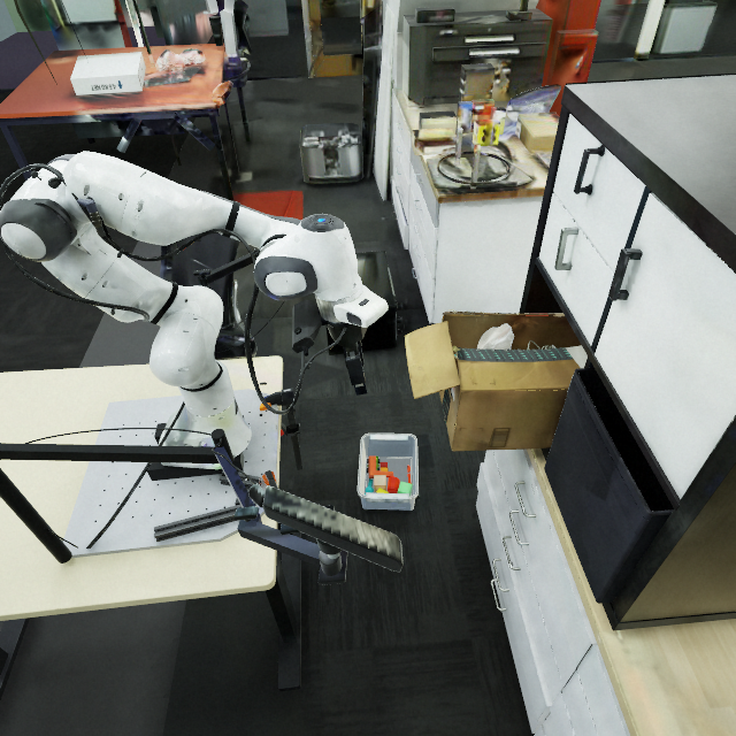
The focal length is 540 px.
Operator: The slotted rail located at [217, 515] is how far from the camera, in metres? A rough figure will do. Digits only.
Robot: 1.2
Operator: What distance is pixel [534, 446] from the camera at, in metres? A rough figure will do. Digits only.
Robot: 1.3
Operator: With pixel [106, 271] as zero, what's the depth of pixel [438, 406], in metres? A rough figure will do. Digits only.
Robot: 1.7
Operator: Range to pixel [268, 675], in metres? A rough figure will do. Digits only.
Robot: 1.8
